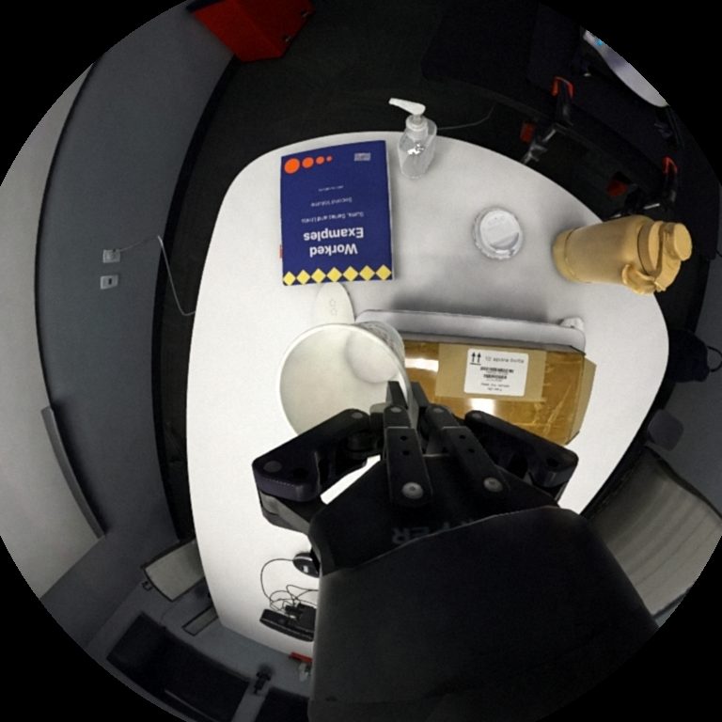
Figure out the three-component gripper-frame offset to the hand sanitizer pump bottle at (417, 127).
right 4.5 cm, then up 26.9 cm, then forward 16.9 cm

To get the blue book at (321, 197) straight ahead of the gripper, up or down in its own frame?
up

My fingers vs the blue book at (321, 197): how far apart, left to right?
left 8.9 cm

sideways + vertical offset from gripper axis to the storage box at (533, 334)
right 20.2 cm, then up 1.0 cm

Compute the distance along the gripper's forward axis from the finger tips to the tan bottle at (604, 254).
around 10.4 cm

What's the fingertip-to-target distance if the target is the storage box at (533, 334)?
around 25.2 cm

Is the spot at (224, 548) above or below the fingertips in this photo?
below

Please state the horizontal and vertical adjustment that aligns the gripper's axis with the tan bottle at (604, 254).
right 28.0 cm, then up 12.9 cm

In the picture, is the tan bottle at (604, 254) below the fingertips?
no

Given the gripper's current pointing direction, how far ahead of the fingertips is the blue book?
around 29.4 cm

